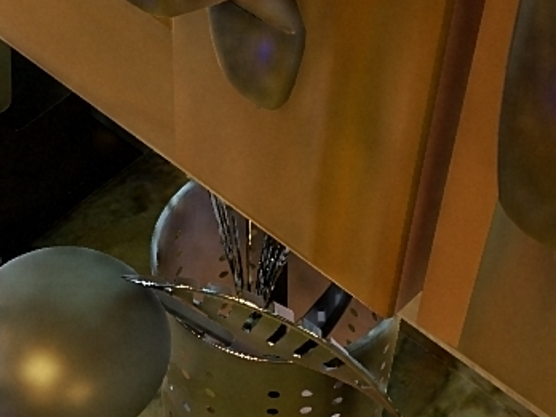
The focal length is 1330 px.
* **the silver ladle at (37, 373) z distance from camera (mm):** 502
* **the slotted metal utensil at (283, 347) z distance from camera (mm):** 557
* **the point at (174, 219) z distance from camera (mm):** 643
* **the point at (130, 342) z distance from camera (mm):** 514
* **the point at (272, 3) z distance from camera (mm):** 159
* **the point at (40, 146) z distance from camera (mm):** 801
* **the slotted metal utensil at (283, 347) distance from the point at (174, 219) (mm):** 113
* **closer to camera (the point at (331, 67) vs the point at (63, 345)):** point at (331, 67)
